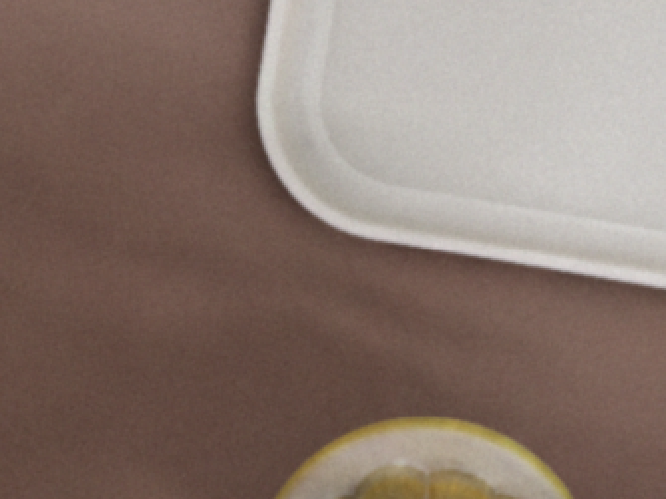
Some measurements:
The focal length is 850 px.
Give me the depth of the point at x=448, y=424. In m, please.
Around 0.146m
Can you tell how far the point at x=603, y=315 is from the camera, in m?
Around 0.219m
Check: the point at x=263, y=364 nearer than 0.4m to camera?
Yep
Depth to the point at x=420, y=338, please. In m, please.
Around 0.229m
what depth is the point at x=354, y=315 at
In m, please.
Around 0.232m
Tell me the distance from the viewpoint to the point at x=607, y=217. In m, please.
Around 0.211m
